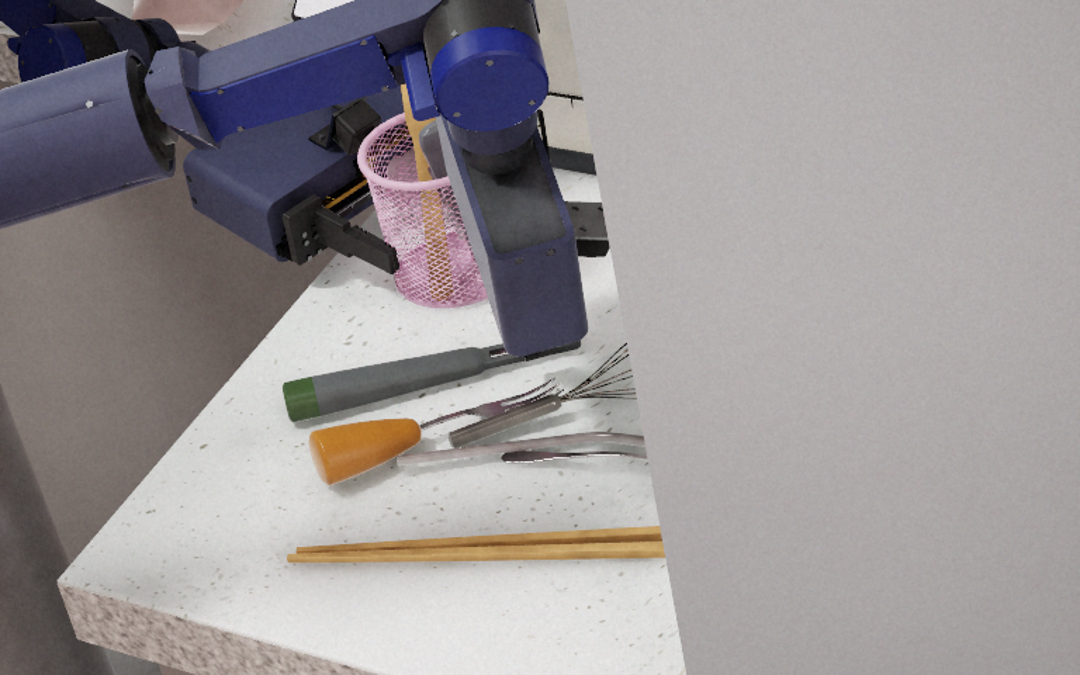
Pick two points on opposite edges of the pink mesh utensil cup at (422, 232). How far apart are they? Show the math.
Real span ≈ 11.8 cm
Edges: (386, 120), (447, 307)
Span in the image = sqrt((447 - 386)^2 + (307 - 120)^2) = 197 px
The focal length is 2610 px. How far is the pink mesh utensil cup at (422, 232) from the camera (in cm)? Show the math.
Distance = focal length * real span / span in the image = 2610 * 11.8 / 197 = 156.3 cm
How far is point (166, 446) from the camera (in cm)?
221.2
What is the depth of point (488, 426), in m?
1.452
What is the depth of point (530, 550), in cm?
137.0
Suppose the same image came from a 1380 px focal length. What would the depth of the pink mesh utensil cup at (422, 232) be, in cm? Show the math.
Distance = focal length * real span / span in the image = 1380 * 11.8 / 197 = 82.7 cm
